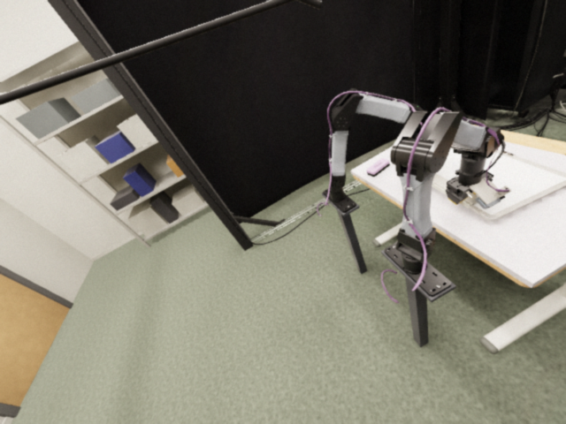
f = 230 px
Can you tell how far the point at [360, 26] is from the camera? Answer in feet. 5.0 feet
Is the point at [520, 85] in excess of 2 feet from the lens? Answer yes or no. yes
Compute the depth of the purple whiteboard eraser located at [372, 171] in camera coordinates. Answer in feet. 3.6 feet
closest to cam between the point at [204, 28] and the point at [465, 78]? the point at [204, 28]
How far does the point at [266, 78] lie from the point of view of this shot? Answer in feet. 5.0 feet
Compute the depth of the point at [371, 250] in camera coordinates. Answer in feet. 5.0 feet
Distance, the purple whiteboard eraser located at [372, 171] to the point at [360, 26]? Answer in feet. 3.7 feet
Please tell me the depth of the point at [275, 74] as seen from the camera. Answer in feet. 5.0 feet
